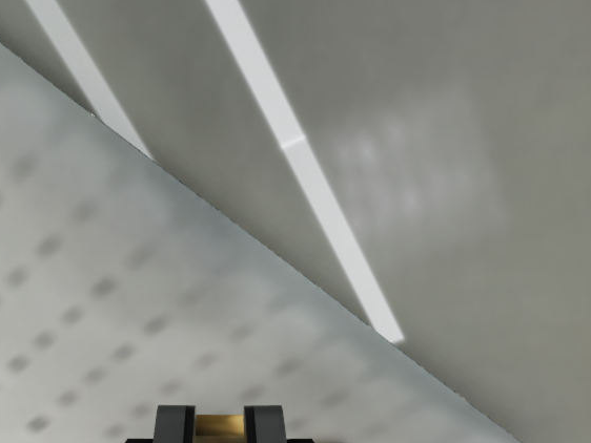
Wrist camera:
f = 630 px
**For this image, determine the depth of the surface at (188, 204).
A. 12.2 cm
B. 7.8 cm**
A. 12.2 cm

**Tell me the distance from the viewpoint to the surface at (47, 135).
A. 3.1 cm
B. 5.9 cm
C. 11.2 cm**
C. 11.2 cm

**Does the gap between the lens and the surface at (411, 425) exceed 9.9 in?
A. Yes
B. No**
B. No

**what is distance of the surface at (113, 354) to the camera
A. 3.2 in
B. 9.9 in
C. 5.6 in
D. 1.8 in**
C. 5.6 in

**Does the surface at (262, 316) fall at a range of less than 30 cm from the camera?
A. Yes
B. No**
A. Yes

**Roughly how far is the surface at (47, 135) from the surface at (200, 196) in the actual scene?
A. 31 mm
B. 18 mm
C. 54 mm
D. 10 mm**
A. 31 mm

